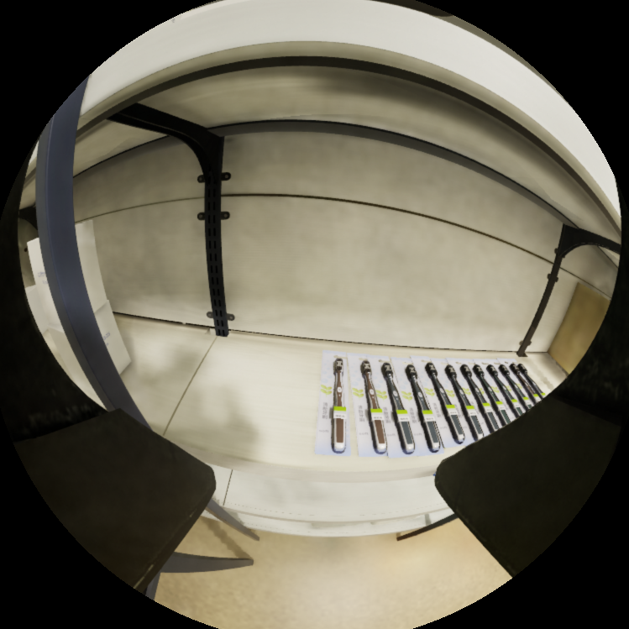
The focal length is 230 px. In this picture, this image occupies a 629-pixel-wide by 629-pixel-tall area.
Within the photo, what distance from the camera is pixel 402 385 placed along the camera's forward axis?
1.289 ft

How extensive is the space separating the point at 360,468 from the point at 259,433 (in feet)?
0.49

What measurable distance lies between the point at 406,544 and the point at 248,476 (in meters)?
1.30

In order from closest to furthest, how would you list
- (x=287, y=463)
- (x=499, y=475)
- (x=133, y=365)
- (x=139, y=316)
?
(x=499, y=475) < (x=287, y=463) < (x=133, y=365) < (x=139, y=316)

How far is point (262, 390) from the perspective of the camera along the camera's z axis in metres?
0.36

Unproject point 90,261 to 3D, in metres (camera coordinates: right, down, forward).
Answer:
(-0.362, -0.085, 0.231)

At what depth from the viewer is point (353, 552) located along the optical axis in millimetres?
827

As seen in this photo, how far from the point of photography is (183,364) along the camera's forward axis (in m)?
0.39

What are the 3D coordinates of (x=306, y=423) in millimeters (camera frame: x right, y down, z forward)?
(-11, 163, 312)

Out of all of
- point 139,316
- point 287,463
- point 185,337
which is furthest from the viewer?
point 139,316

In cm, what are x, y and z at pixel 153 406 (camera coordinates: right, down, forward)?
(-26.7, 15.1, 28.8)

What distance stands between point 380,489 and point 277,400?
522 mm

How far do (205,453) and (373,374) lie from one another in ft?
1.05

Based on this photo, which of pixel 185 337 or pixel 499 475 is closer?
pixel 499 475

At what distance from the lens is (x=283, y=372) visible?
40.6 centimetres

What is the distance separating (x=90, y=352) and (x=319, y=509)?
665 mm

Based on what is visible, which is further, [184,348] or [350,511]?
[350,511]

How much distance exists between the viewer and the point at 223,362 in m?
0.41

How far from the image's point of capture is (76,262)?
114 mm

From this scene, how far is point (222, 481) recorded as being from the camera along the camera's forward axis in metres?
0.52

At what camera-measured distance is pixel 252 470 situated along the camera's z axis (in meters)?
0.26

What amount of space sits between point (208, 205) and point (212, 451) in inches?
16.46

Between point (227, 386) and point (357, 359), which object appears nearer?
point (227, 386)
